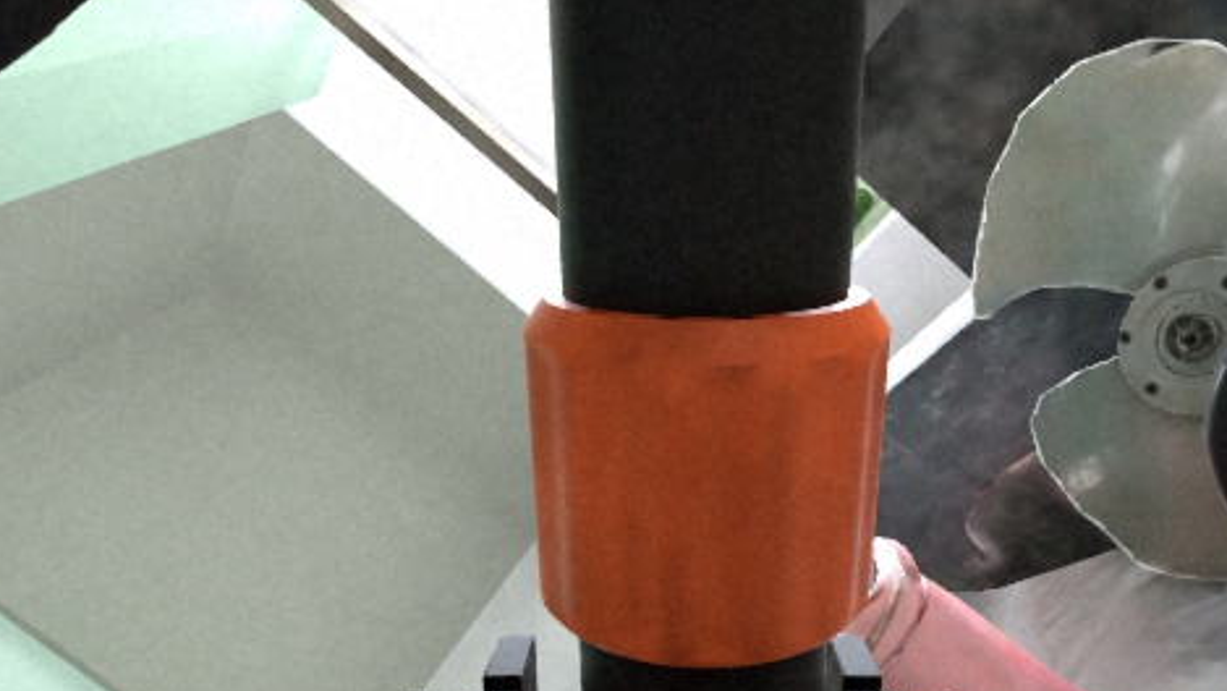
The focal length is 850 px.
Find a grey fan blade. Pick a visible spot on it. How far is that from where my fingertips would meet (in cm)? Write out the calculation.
Where the fingertips would meet: at (681, 677), depth: about 18.1 cm
Grey fan blade: at (1157, 200), depth: about 58.9 cm
Ahead = object depth - fingertip depth = 58.9 - 18.1 = 40.8 cm
Right of the fingertips: about 33.7 cm
Down from the fingertips: about -22.8 cm
Total distance = sqrt(ahead^2 + right^2 + down^2) = sqrt(40.8^2 + 33.7^2 + (-22.8)^2) = 57.6 cm
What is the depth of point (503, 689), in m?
0.17
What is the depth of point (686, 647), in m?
0.12
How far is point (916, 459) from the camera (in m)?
1.05
